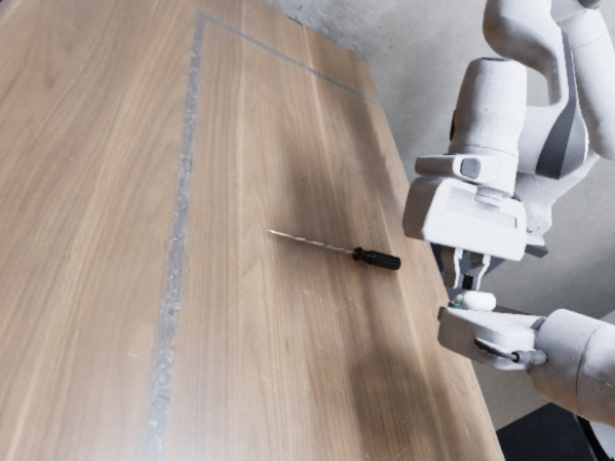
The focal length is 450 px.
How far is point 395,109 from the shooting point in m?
1.41

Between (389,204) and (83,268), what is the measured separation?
21.04 inches

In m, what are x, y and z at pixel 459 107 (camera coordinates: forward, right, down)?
(0.528, 0.195, -0.158)

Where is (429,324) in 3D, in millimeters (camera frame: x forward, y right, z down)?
(727, 202, 140)

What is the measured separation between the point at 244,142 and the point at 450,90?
2.943 feet

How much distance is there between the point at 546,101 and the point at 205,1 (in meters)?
1.16

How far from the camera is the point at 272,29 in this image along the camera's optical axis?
3.426ft

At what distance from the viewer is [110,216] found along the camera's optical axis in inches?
21.51

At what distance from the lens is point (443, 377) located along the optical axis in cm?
67.6

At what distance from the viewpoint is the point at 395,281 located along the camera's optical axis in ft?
2.44

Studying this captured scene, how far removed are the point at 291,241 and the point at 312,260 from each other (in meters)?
0.04

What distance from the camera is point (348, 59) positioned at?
1.20 m

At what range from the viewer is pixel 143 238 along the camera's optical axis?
0.55 m

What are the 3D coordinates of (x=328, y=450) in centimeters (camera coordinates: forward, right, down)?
(52.4, 3.1, 22.0)

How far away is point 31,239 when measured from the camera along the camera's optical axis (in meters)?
0.49

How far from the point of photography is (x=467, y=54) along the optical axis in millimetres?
1262

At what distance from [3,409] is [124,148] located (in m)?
0.31
